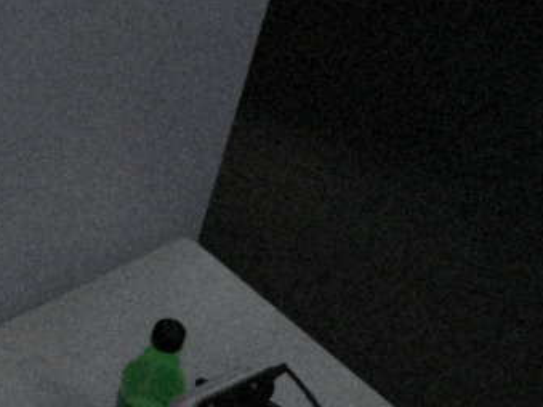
depth order the point at [178, 260] vs the point at [162, 63] - farther - The point at [178, 260]
depth reading for the point at [109, 71] - 71.4 cm
the point at [109, 71] → the point at [470, 353] length - 182.6 cm
d_depth(the point at [309, 210], the point at [470, 353]) - 36.6 cm
